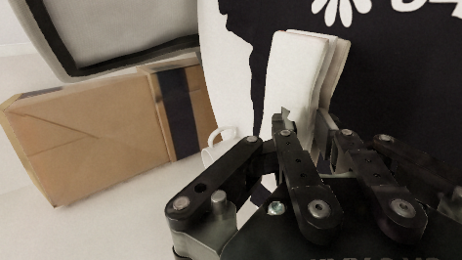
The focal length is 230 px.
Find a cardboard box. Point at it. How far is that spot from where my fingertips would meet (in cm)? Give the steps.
Where the fingertips would meet: at (301, 118), depth ≈ 17.0 cm
Cardboard box: at (122, 139), depth ≈ 120.5 cm
Ahead = object depth - fingertip depth = 120.5 - 17.0 = 103.5 cm
Right of the fingertips ≈ -76.6 cm
Down from the fingertips ≈ 15.8 cm
Straight-line distance = √(ahead² + right² + down²) = √(103.5² + (-76.6)² + 15.8²) = 129.7 cm
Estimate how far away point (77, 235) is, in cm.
97.2
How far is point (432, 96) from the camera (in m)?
0.23
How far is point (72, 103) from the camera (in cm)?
105.3
